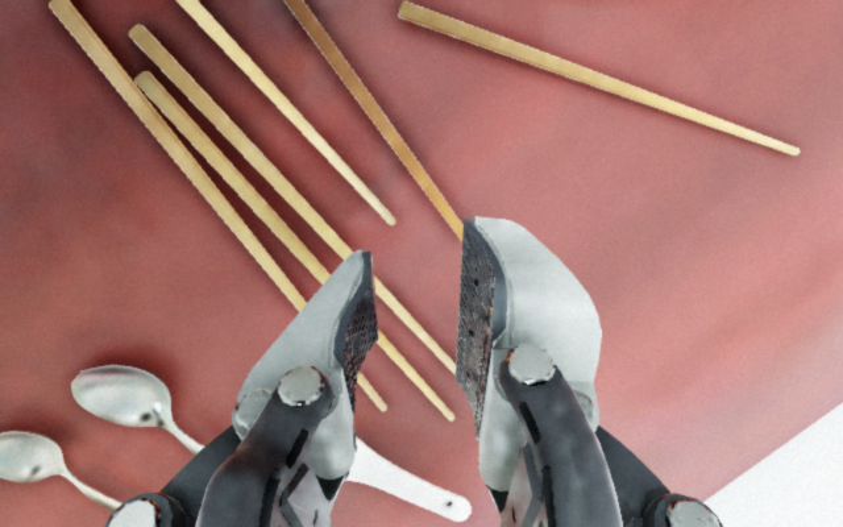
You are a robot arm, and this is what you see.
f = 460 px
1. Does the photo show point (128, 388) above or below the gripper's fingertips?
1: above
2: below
2: below
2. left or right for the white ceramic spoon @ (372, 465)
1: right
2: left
2: left
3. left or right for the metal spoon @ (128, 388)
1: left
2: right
1: left
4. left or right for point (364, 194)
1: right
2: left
2: left
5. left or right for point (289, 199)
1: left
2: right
1: left
